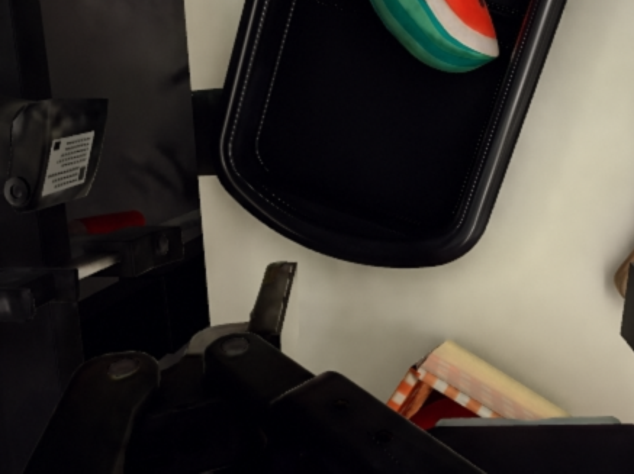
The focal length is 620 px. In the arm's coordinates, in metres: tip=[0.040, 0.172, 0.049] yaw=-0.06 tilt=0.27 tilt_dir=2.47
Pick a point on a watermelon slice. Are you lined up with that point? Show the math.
Watermelon slice: at (412, 0)
Spot straight below the gripper: (469, 193)
Error right in the image: about -0.029 m
Error up in the image: about 0.091 m
Image right, in the arm's axes = (cos(yaw), sin(yaw)) = (cos(-0.06), sin(-0.06)) = (0.998, -0.060)
Image up, in the arm's axes = (-sin(yaw), cos(yaw)) = (0.060, 0.998)
Move = error right * image right + error up * image up = -0.029 * (0.998, -0.060) + 0.091 * (0.060, 0.998) = (-0.023, 0.093) m
New position = tip + move = (0.040, 0.172) + (-0.023, 0.093) = (0.017, 0.265) m
Length of the move = sqrt((-0.023)^2 + 0.093^2) = 0.096 m
Lined up (within 0.02 m)? 0.096 >= 0.02, so no
